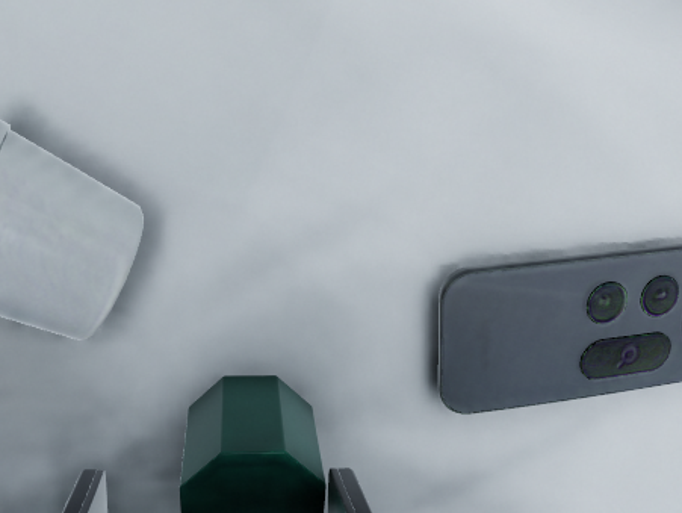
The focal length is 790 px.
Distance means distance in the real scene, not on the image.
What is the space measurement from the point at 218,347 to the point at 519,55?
0.380 ft

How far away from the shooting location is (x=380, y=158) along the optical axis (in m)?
0.207

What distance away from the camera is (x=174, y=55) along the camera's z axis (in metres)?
0.190

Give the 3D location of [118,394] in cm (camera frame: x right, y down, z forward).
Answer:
(-6.5, 4.1, 22.1)

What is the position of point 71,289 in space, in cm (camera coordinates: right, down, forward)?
(-6.0, 0.7, 16.7)

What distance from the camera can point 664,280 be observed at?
220 mm

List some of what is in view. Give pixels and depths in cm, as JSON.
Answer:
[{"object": "green block", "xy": [241, 419], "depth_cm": 20.0}, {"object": "white tapered cylinder", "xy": [29, 214], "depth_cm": 15.9}]

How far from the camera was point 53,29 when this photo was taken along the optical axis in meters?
0.183

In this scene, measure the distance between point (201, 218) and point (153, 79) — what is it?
0.129 feet

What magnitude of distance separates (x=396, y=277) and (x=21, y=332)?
0.108m

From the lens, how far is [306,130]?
0.202 m

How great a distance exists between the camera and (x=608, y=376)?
0.751ft

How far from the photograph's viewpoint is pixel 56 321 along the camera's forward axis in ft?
0.563

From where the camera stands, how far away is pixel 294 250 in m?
0.212

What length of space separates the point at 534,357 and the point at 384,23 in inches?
4.06
